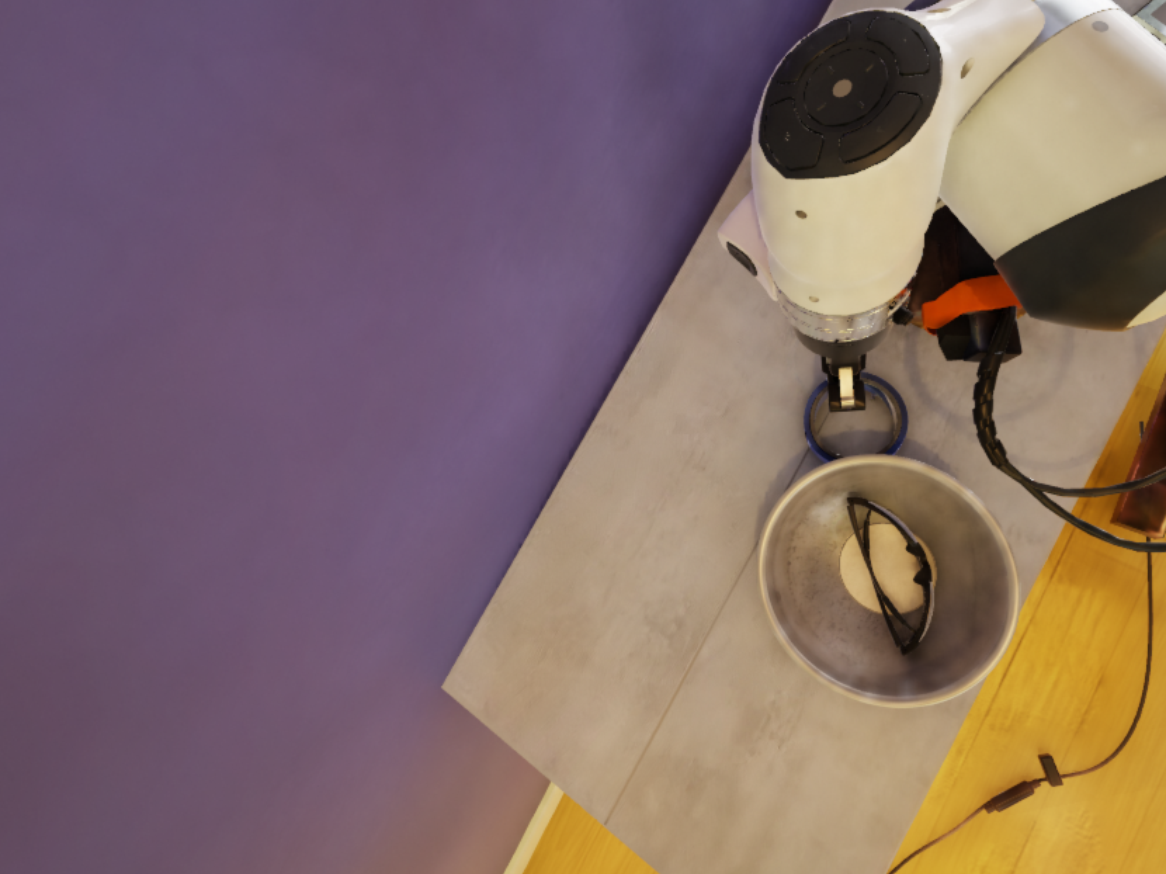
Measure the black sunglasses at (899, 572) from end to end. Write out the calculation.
True span ≈ 11.2 cm
Edges: (876, 504), (922, 637)
Apparent span = √((922 - 876)² + (637 - 504)²) = 141 px
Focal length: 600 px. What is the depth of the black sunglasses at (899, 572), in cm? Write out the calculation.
Depth = focal length · true span / apparent span = 600 · 11.2 / 141 = 47.7 cm
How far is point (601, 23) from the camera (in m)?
0.43
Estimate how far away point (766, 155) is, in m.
0.26
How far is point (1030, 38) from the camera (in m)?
0.24
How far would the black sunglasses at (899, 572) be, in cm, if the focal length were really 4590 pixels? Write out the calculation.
Depth = focal length · true span / apparent span = 4590 · 11.2 / 141 = 364.6 cm
